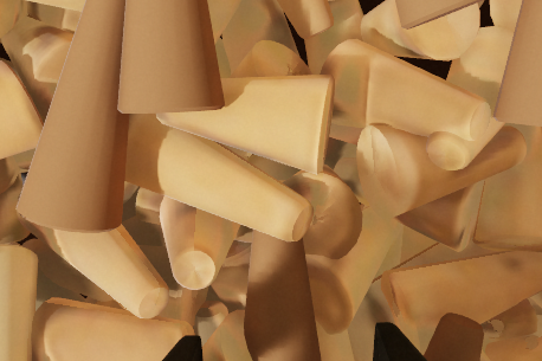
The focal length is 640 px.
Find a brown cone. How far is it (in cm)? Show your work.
Location: (272, 285)
Edges: (244, 313), (312, 303)
Apparent span = √((312 − 244)² + (313 − 303)²) = 69 px
True span ≈ 1.2 cm
Depth = focal length × true span ÷ apparent span = 640 × 1.2 ÷ 69 = 11.1 cm
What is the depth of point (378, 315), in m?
0.13
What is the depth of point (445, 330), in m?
0.11
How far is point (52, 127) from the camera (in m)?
0.10
